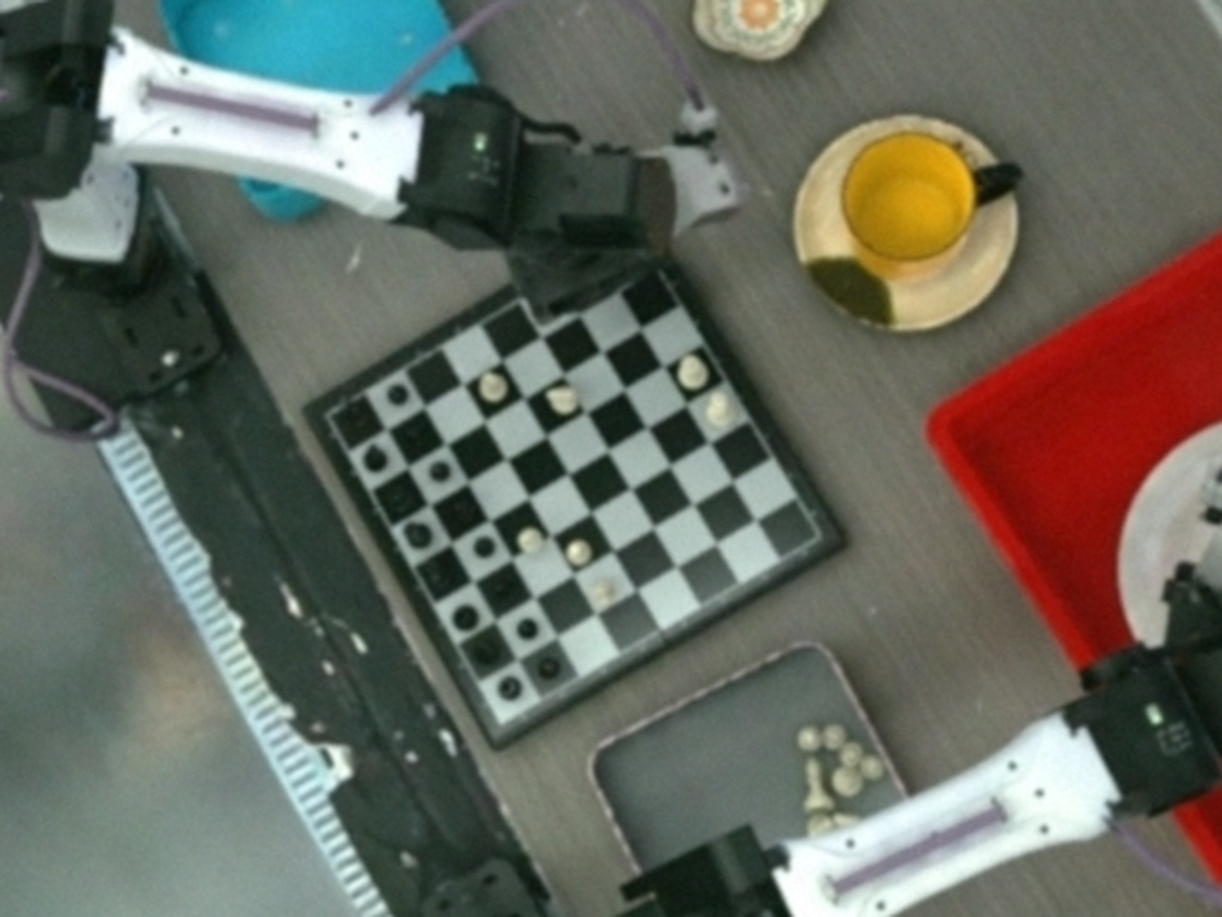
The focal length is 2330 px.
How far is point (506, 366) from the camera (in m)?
1.65
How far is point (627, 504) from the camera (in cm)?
162.5
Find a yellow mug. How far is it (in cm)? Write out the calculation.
Position in the image: (908, 229)
Edge pixels: (857, 259), (957, 149)
Size in pixels = √((957 - 857)² + (259 - 149)²) = 149 px
True size ≈ 9.9 cm
Distance = focal length · true size / size in pixels = 2330 · 9.9 / 149 = 154.8 cm
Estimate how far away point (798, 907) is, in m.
1.16
